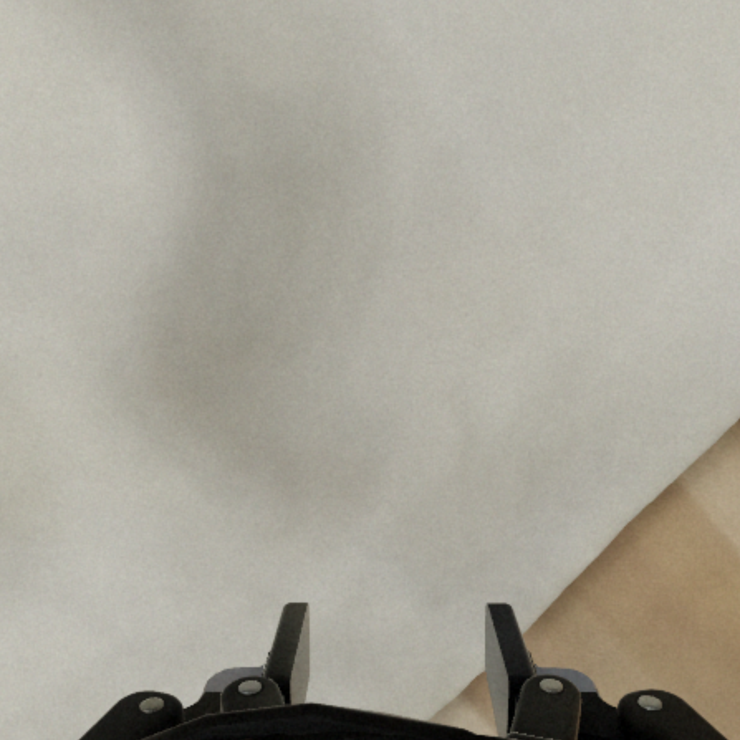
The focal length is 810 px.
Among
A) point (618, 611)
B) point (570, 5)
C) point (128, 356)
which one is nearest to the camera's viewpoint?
point (128, 356)

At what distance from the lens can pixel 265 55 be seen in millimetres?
201

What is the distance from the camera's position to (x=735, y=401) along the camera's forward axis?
0.784 ft

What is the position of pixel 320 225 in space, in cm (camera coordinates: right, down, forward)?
(-1.3, -3.8, 21.6)

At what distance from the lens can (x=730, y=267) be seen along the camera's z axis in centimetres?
22.5

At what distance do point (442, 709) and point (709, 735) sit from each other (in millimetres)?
154

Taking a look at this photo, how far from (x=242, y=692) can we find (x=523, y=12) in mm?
177

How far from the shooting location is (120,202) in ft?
0.605

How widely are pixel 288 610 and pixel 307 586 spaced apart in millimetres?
48

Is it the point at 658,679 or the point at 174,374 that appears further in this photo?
the point at 658,679

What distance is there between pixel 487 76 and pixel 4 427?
0.155 m

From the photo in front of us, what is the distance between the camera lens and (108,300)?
0.184 meters

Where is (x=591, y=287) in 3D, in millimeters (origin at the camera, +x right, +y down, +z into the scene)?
(63, -23, 228)

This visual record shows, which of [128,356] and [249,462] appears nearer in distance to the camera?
[128,356]

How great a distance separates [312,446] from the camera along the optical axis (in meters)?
0.222

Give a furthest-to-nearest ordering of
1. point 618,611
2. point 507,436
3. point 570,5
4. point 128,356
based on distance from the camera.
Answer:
1. point 618,611
2. point 507,436
3. point 570,5
4. point 128,356

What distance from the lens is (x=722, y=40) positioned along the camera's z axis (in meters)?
0.209

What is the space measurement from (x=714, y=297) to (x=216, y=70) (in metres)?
0.147

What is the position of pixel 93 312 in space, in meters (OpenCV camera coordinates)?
(-0.062, -0.013, 0.184)

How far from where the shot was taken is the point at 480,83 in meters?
0.218

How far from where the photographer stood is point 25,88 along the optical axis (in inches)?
7.16

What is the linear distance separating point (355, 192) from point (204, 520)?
0.320 ft

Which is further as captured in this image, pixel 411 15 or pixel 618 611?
pixel 618 611
